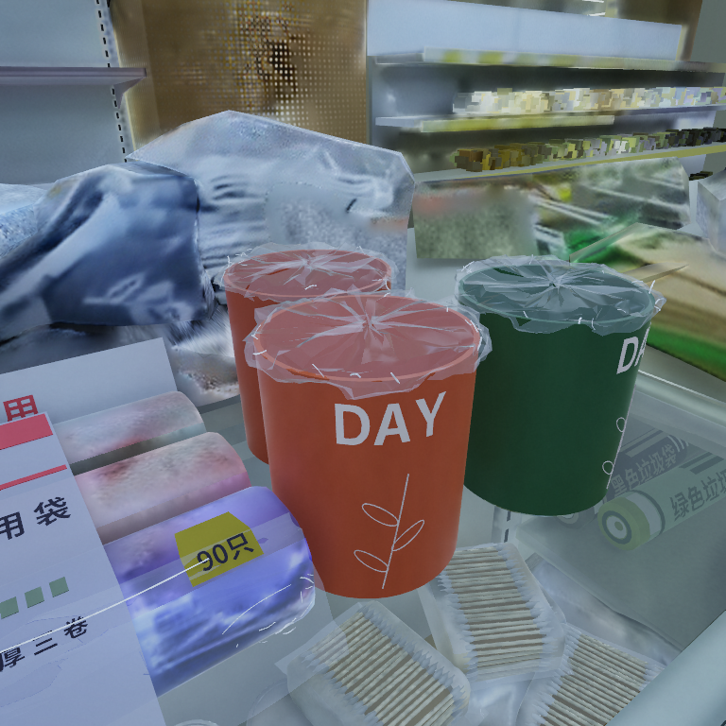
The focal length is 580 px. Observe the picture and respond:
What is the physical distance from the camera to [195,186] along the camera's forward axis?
0.378 metres

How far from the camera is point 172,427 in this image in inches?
9.44

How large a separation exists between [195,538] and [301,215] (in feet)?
0.942

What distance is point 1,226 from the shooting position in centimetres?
26.2

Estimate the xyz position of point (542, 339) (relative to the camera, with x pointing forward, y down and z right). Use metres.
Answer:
(0.208, -0.008, 0.065)

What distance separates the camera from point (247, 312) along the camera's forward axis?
0.244 m

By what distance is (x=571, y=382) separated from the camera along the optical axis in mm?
213

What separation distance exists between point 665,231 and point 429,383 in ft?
1.865

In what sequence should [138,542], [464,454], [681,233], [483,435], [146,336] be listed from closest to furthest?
[138,542] → [464,454] → [483,435] → [146,336] → [681,233]

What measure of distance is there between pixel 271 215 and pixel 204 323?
0.101 m

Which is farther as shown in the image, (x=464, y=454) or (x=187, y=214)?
(x=187, y=214)

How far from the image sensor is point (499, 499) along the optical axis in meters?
0.246

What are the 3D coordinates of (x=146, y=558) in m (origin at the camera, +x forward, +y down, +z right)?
(0.168, 0.057, -0.063)

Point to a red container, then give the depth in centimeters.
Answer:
[337, 444], 17.5 centimeters

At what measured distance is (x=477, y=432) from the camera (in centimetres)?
24.2

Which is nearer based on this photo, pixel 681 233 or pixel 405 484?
pixel 405 484

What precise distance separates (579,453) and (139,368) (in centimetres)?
20.1

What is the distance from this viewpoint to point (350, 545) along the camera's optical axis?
19.3cm
